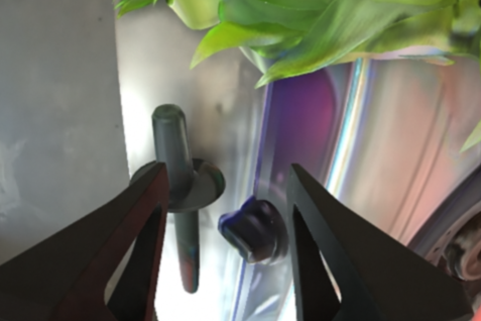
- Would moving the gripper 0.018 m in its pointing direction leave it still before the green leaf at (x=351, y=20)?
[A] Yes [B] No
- [A] Yes
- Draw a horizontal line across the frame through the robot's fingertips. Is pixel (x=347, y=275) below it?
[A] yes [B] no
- [A] yes
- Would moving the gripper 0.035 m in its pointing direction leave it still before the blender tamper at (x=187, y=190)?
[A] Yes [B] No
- [A] Yes
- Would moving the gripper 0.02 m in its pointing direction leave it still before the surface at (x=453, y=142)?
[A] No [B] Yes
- [B] Yes
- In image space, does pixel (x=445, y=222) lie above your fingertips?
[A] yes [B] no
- [B] no
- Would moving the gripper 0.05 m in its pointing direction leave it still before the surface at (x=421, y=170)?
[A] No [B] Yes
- [A] No
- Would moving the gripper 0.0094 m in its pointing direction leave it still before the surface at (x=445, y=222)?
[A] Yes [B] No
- [A] Yes
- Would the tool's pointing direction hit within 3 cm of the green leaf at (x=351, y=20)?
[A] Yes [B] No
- [B] No
